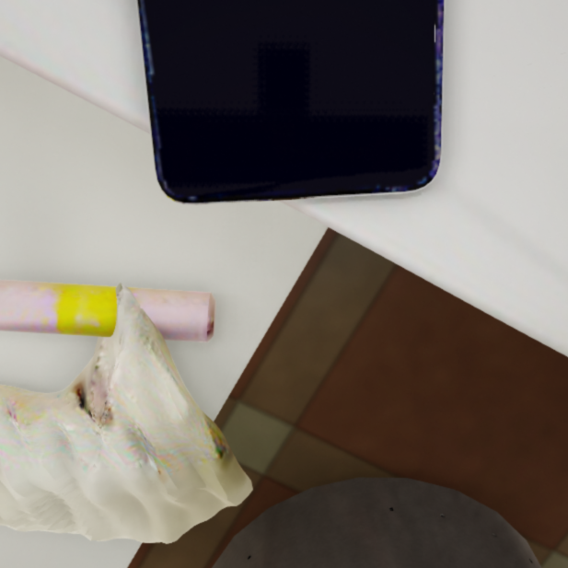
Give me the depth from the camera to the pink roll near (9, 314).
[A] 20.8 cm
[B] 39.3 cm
[B]
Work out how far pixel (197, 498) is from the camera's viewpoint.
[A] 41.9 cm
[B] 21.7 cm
[A]
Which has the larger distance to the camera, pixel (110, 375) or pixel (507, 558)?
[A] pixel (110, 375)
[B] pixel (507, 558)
[B]
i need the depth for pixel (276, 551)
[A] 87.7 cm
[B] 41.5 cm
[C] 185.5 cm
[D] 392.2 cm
[A]
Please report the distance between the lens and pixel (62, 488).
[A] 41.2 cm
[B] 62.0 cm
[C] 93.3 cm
[A]
